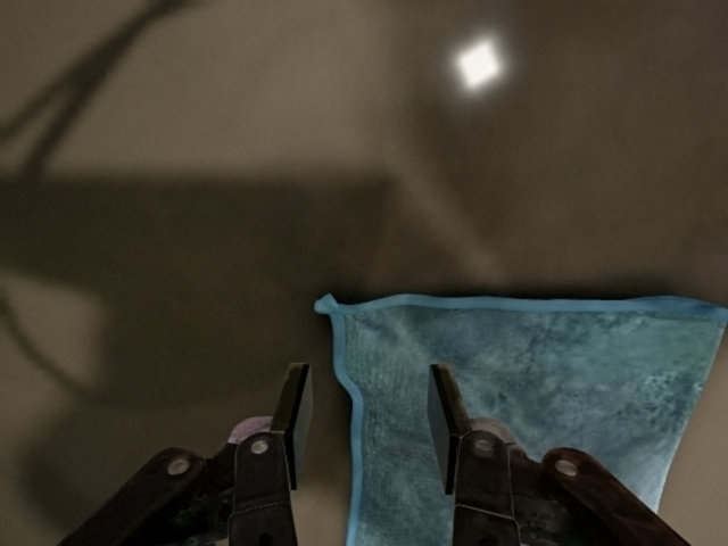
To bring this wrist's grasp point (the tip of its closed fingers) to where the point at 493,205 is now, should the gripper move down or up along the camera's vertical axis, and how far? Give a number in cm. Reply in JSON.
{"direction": "up", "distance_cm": 6.6}

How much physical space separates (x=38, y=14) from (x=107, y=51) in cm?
2.4

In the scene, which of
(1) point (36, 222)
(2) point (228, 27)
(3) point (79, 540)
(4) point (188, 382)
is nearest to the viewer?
(3) point (79, 540)

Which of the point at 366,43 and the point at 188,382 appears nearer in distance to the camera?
the point at 366,43

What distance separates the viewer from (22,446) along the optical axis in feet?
0.65

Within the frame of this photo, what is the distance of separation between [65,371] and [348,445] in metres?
0.13

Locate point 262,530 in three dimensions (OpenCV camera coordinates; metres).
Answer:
(-0.019, 0.048, 0.076)

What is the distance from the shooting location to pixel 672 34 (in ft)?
0.45

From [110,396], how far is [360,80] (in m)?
0.18

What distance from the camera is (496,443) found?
0.10m

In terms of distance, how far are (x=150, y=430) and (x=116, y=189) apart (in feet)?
0.38

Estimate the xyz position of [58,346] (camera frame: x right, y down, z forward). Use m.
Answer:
(-0.135, 0.032, 0.179)

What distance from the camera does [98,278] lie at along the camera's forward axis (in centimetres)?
16.8

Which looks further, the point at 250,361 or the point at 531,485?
the point at 250,361

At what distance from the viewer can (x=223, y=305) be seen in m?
0.17

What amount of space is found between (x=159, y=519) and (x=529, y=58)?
0.554ft

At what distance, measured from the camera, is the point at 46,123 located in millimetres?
147

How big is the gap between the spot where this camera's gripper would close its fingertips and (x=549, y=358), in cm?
7.9

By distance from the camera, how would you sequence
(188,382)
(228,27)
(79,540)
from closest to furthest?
(79,540) → (228,27) → (188,382)

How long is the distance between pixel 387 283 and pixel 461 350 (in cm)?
4.2

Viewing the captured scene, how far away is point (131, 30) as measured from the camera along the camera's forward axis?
136mm

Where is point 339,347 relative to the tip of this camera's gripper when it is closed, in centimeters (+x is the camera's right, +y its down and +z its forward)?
(-1.1, -1.2, 0.6)

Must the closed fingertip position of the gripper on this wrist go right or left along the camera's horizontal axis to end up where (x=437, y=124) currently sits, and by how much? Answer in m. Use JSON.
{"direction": "right", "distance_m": 0.025}

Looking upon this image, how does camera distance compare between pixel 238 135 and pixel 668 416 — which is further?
pixel 668 416

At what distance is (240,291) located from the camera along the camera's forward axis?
0.555ft

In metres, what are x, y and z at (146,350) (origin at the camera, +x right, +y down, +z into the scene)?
(-0.096, 0.034, 0.179)

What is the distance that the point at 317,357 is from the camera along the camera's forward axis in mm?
180
